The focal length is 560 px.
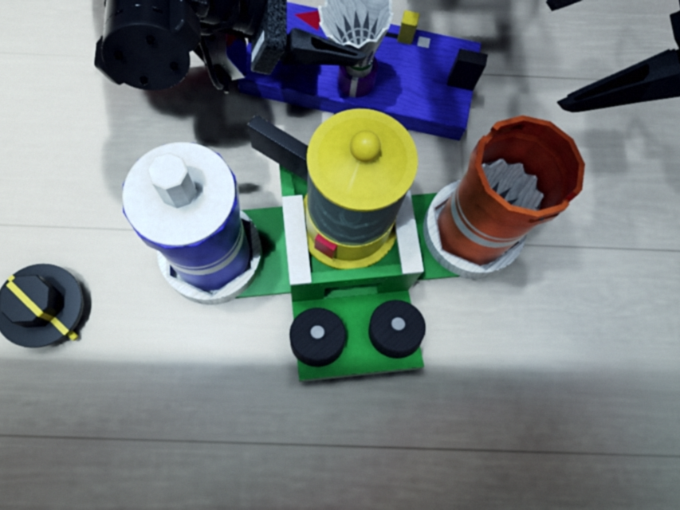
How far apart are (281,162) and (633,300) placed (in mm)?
372

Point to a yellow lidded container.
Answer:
(340, 221)

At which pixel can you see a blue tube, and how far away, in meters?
(213, 274), 0.477 meters

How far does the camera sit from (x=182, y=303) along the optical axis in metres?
0.532

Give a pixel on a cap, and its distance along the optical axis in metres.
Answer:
[24,316], 0.473 metres

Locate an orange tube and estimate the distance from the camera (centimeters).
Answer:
(477, 220), 46.1 centimeters

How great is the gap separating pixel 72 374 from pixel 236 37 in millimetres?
347

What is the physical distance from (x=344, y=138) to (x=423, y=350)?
24.5 cm

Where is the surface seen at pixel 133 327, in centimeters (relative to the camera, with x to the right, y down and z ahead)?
(-19.4, 6.9, 52.3)

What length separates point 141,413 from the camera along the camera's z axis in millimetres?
501

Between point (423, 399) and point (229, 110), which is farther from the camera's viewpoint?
point (229, 110)

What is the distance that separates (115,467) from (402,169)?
0.358 metres

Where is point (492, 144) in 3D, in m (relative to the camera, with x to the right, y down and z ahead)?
(0.121, -0.088, 0.453)

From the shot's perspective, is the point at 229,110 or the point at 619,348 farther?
the point at 229,110

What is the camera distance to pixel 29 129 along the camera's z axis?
0.574 metres

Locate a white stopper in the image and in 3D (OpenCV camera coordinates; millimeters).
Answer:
(178, 204), at (-111, -35, 383)

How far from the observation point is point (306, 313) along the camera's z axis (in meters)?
0.505

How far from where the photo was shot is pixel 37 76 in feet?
1.943

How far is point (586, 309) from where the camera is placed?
1.825 ft

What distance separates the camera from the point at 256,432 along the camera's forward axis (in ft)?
1.651

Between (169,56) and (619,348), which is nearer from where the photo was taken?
(169,56)

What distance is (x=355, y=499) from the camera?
49.3cm
